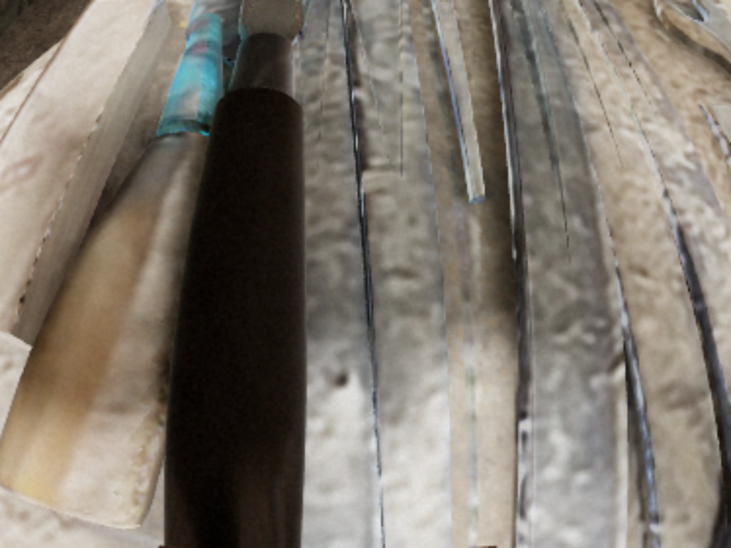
A string stretched from the long dark metal bar at (x=561, y=280) to the long tapered metal strip at (x=724, y=298) would measure 6.4 cm.
From the lens, the long dark metal bar at (x=561, y=280) is about 14.7 cm away.
The distance between the lens and the narrow grey metal bar at (x=380, y=130) is 16.7 cm.
From the camera's viewpoint, the farther of the long dark handled chisel at (x=245, y=464) and the pale beige block at (x=67, y=108) is the pale beige block.
Of pixel (x=227, y=241) and the long tapered metal strip at (x=724, y=298), the one in front from the camera's view is pixel (x=227, y=241).
The estimated depth of pixel (x=282, y=284) from the camera is 12.0 cm.
Of pixel (x=210, y=284) and pixel (x=706, y=208), the more distant from the viewpoint is pixel (x=706, y=208).
Looking through the camera, pixel (x=712, y=30) is about 20.9 cm away.
